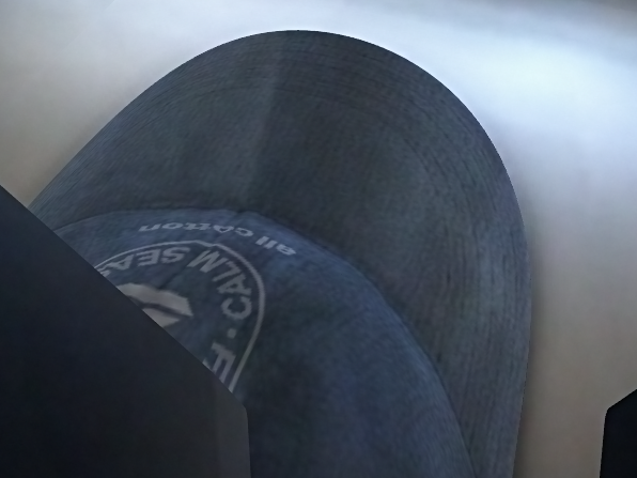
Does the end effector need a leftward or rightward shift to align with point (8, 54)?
Pretty sure it's left.

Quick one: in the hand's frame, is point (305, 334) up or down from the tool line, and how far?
You'd move 26 mm down.

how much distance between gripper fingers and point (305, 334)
It measures 81 mm.

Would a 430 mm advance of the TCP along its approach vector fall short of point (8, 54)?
no

